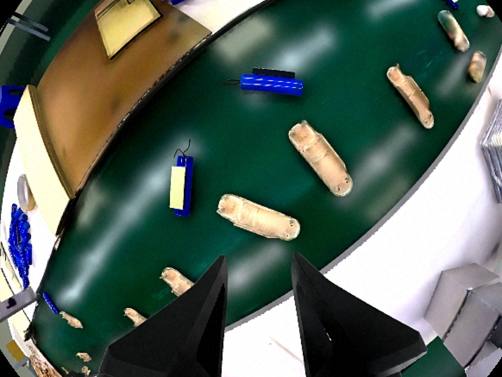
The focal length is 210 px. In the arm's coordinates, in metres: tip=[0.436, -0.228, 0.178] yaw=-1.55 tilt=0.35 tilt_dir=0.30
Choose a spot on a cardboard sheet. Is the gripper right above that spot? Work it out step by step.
Cardboard sheet: at (75, 126)
Spot straight below the gripper: (266, 214)
Offset right in the picture ≈ -0.286 m
Offset up in the picture ≈ 0.133 m
Picture right, in the arm's axes = (cos(yaw), sin(yaw)) = (cos(-1.55), sin(-1.55)) = (0.021, -1.000)
Picture up, in the arm's axes = (-sin(yaw), cos(yaw)) = (1.000, 0.021)
Move = offset right × picture right + offset up × picture up = -0.286 × (0.021, -1.000) + 0.133 × (1.000, 0.021) = (0.127, 0.289) m
Goal = tip + move = (0.436, -0.228) + (0.127, 0.289) = (0.563, 0.061) m
Length of the move = √(0.127² + 0.289²) = 0.316 m
Lined up (within 0.02 m)? 0.316 ≥ 0.02, so no
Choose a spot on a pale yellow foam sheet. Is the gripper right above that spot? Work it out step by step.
Pale yellow foam sheet: at (126, 12)
Spot straight below the gripper: (266, 214)
Offset right in the picture ≈ -0.204 m
Offset up in the picture ≈ 0.313 m
Picture right, in the arm's axes = (cos(yaw), sin(yaw)) = (cos(-1.55), sin(-1.55)) = (0.021, -1.000)
Picture up, in the arm's axes = (-sin(yaw), cos(yaw)) = (1.000, 0.021)
Move = offset right × picture right + offset up × picture up = -0.204 × (0.021, -1.000) + 0.313 × (1.000, 0.021) = (0.309, 0.211) m
Goal = tip + move = (0.436, -0.228) + (0.309, 0.211) = (0.745, -0.017) m
Length of the move = √(0.309² + 0.211²) = 0.374 m
Lined up (within 0.02 m)? 0.374 ≥ 0.02, so no
